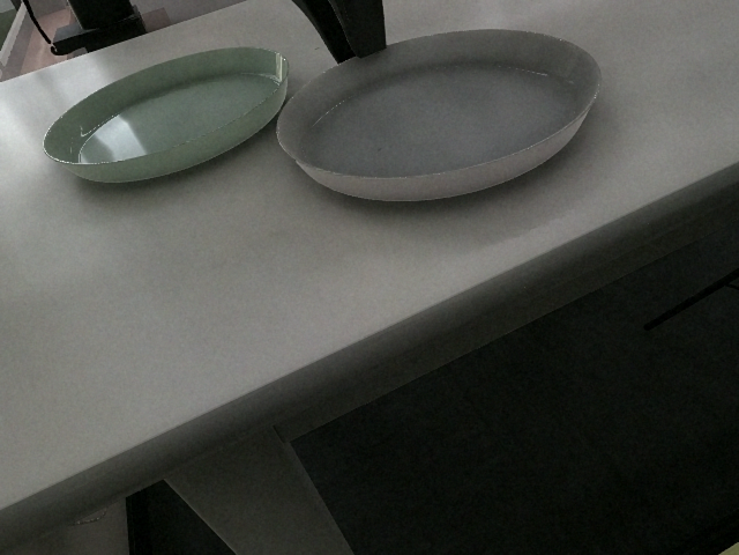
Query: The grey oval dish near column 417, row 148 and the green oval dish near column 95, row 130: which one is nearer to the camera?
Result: The grey oval dish.
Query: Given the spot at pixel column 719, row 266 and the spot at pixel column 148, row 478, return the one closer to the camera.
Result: The spot at pixel column 148, row 478.
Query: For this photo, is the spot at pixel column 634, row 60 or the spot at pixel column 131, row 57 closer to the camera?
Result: The spot at pixel column 634, row 60.
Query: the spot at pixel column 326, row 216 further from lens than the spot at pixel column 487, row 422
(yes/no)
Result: No.
